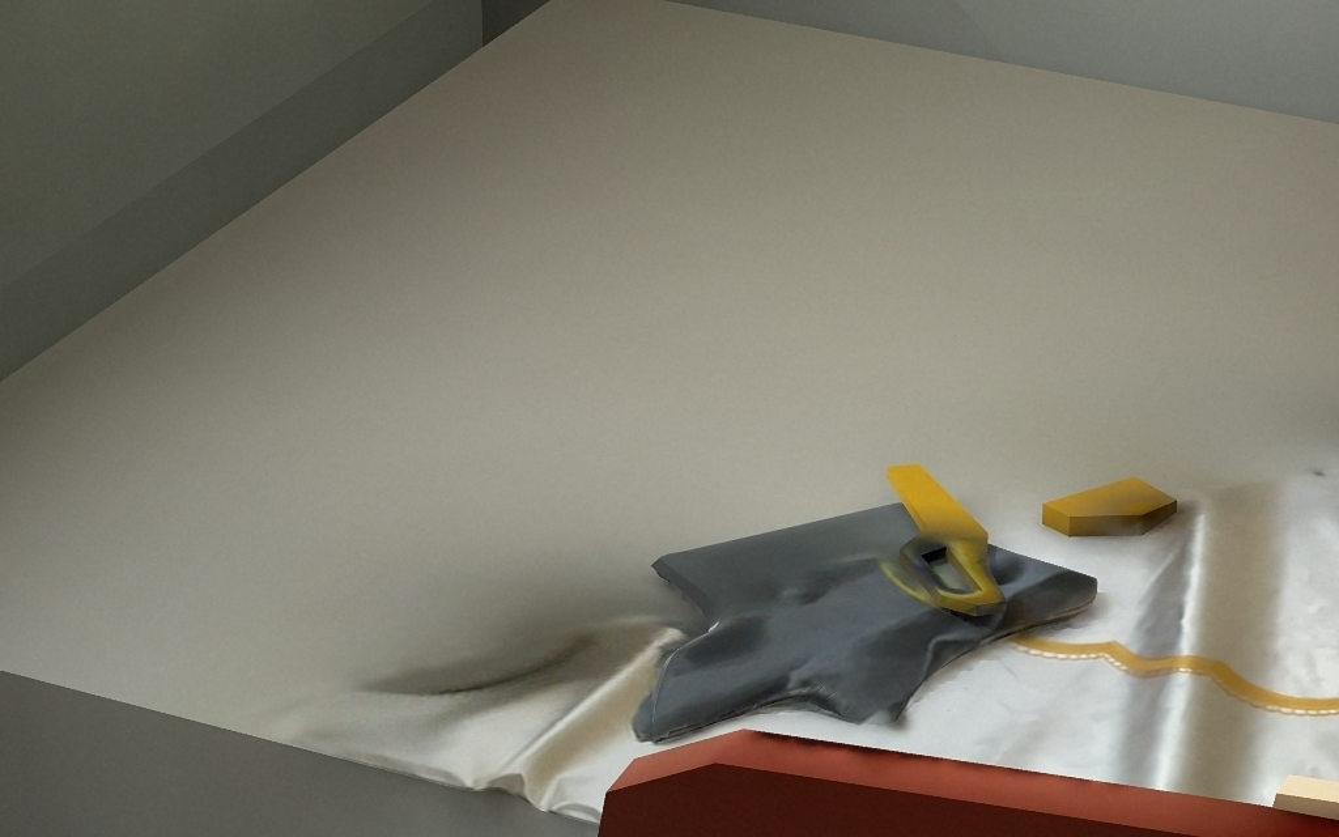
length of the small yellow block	0.06 meters.
